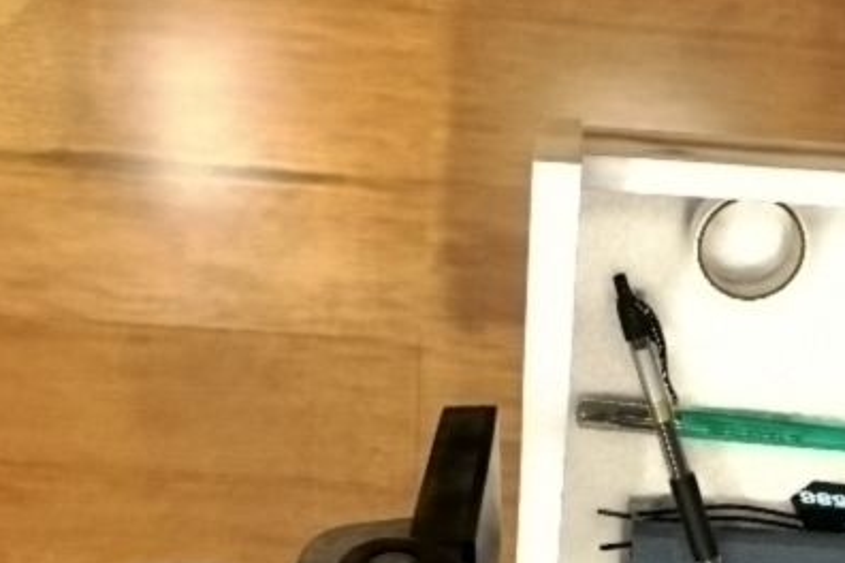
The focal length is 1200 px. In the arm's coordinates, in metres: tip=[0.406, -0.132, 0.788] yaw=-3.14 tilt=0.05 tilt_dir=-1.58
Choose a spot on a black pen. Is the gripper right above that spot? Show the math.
Black pen: at (683, 485)
Where the gripper would land: (621, 22)
Gap right in the picture: about 0.013 m
Gap up in the picture: about -0.148 m
Picture right, in the arm's axes = (cos(yaw), sin(yaw)) = (cos(-3.14), sin(-3.14)) = (-1.000, -0.002)
Picture up, in the arm's axes = (-sin(yaw), cos(yaw)) = (0.002, -1.000)
Move = gap right * picture right + gap up * picture up = 0.013 * (-1.000, -0.002) + (-0.148) * (0.002, -1.000) = (-0.013, 0.148) m
Goal = tip + move = (0.406, -0.132) + (-0.013, 0.148) = (0.393, 0.016) m
Length of the move = sqrt((-0.013)^2 + 0.148^2) = 0.149 m
Lined up (within 0.02 m)? 0.149 >= 0.02, so no
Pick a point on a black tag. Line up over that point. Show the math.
Black tag: at (839, 504)
Where the gripper would land: (621, 22)
Gap right in the picture: about 0.085 m
Gap up in the picture: about -0.170 m
Picture right, in the arm's axes = (cos(yaw), sin(yaw)) = (cos(-3.14), sin(-3.14)) = (-1.000, -0.002)
Picture up, in the arm's axes = (-sin(yaw), cos(yaw)) = (0.002, -1.000)
Move = gap right * picture right + gap up * picture up = 0.085 * (-1.000, -0.002) + (-0.170) * (0.002, -1.000) = (-0.085, 0.170) m
Goal = tip + move = (0.406, -0.132) + (-0.085, 0.170) = (0.321, 0.038) m
Length of the move = sqrt((-0.085)^2 + 0.170^2) = 0.190 m
Already lined up (within 0.02 m)? 0.190 >= 0.02, so no
